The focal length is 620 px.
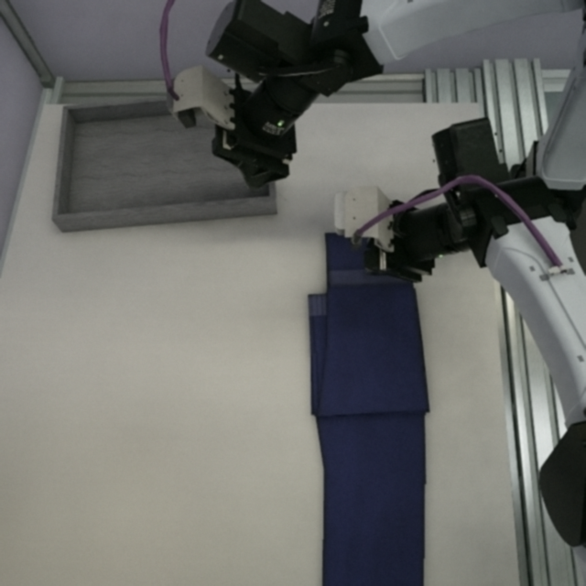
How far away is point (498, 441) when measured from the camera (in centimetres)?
76.5

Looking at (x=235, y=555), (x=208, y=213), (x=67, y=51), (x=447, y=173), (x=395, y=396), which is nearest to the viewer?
(x=447, y=173)

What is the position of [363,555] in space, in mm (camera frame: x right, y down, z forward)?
(82, 306, 720)

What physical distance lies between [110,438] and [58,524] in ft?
0.383

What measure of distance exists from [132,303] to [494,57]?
0.689m

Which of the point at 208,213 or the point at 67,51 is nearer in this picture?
the point at 208,213

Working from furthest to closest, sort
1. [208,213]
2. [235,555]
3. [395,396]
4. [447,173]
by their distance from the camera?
[208,213]
[395,396]
[235,555]
[447,173]

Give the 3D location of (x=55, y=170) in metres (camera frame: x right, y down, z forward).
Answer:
(-0.371, -0.191, 0.963)

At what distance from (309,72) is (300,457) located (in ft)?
1.492

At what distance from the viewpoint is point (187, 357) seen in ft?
2.729

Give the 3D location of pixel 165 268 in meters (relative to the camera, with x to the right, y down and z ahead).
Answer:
(-0.183, -0.035, 0.886)

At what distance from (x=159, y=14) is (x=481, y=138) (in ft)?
1.868

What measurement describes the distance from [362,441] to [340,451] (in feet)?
0.099

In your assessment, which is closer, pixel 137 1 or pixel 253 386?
pixel 253 386

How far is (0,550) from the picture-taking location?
751mm

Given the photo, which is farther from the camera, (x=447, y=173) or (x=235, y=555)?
(x=235, y=555)

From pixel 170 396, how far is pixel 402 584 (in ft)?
1.190

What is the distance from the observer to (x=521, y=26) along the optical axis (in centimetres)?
93.4

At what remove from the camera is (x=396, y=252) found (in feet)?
2.216

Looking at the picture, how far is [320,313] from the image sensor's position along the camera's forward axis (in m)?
0.835

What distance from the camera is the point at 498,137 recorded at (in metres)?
0.948

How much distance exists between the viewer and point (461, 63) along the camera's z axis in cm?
101.0

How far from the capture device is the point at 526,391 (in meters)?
0.796
